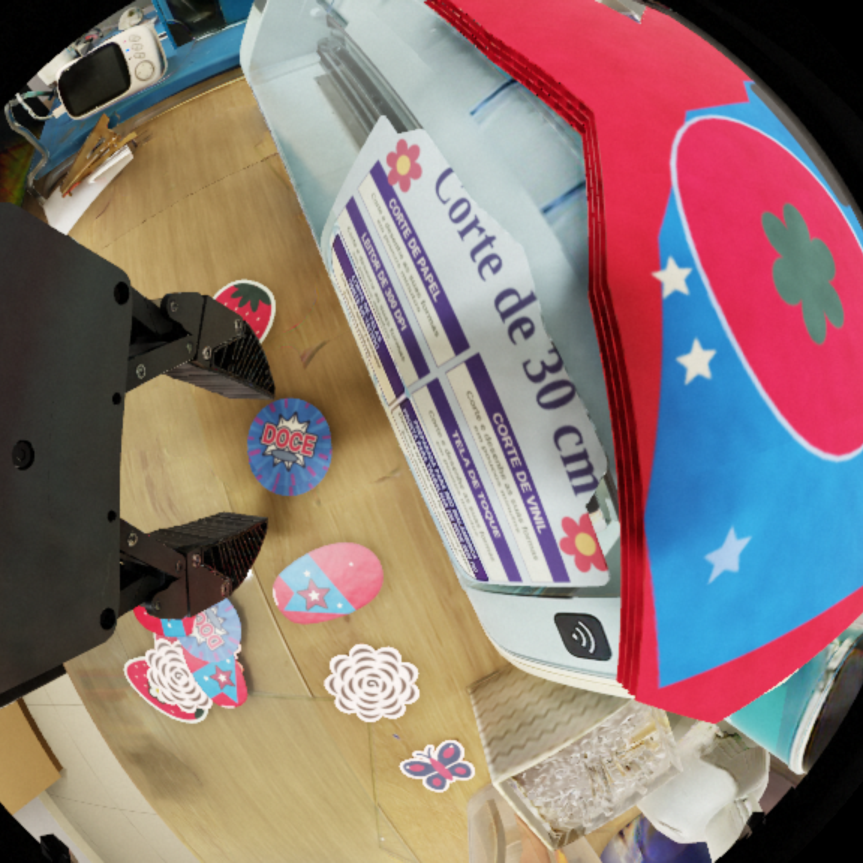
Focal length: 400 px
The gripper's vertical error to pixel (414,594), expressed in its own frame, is eight centimetres down.
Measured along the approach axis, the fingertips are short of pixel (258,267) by four centimetres.
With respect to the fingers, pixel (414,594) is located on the right.
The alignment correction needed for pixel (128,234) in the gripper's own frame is fifteen centimetres to the left and eighteen centimetres up.
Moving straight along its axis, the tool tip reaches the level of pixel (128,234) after three centimetres.
